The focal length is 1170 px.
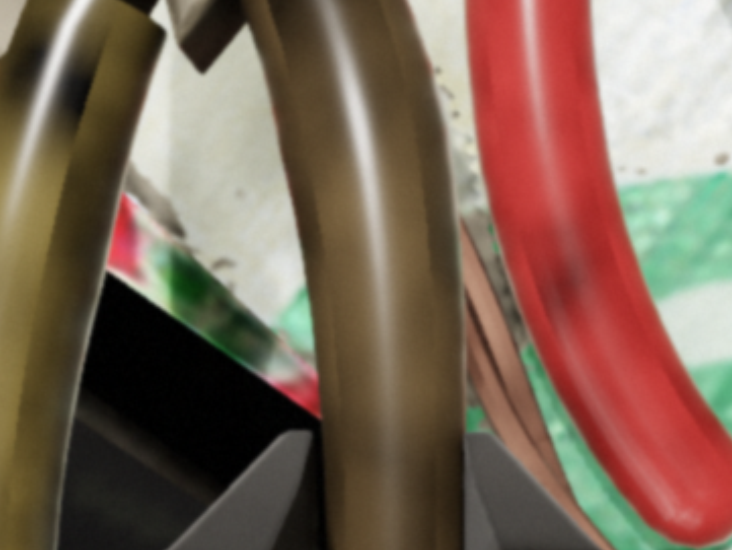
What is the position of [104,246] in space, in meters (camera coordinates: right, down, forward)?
(-0.027, -0.003, 0.122)

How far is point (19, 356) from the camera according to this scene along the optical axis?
0.12 meters

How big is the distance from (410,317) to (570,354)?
62 millimetres

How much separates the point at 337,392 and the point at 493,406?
0.220 ft

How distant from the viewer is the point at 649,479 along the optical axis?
0.536ft

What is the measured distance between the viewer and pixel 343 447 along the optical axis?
0.11m

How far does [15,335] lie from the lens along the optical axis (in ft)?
0.38

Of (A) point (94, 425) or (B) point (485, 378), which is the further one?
(A) point (94, 425)

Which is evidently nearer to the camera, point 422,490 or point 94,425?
point 422,490

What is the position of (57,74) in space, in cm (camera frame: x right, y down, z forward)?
(-3.0, -2.0, 11.7)

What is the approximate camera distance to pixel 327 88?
11.2cm

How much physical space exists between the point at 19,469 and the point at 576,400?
3.24 inches

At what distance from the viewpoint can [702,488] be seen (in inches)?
6.35

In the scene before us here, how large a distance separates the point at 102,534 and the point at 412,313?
28.2 cm

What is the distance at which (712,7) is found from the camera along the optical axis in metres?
0.18

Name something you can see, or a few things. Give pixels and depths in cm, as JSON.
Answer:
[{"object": "red handled pliers", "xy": [688, 494], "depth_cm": 16.1}]

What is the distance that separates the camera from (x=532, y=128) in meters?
0.17

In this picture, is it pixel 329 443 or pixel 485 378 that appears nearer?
pixel 329 443
